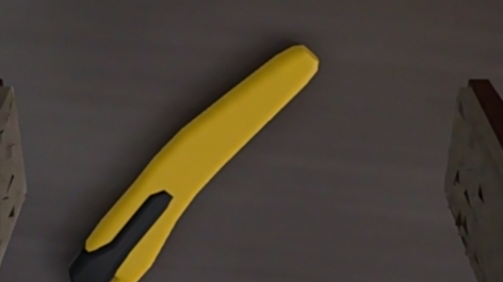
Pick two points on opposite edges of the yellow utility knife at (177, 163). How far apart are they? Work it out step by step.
Real size ~ 1.6 cm
Edges: (161, 150), (203, 185)
Apparent size = sqrt((203 - 161)**2 + (185 - 150)**2) = 55 px
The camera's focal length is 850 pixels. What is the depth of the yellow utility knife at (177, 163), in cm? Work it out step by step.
Distance from the camera = focal length * real size / apparent size = 850 * 1.6 / 55 = 24.7 cm
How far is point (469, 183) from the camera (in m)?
0.137
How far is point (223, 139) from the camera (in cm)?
23.4
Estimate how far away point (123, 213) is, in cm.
24.2
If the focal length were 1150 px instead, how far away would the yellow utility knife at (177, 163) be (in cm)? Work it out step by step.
Distance from the camera = focal length * real size / apparent size = 1150 * 1.6 / 55 = 33.5 cm
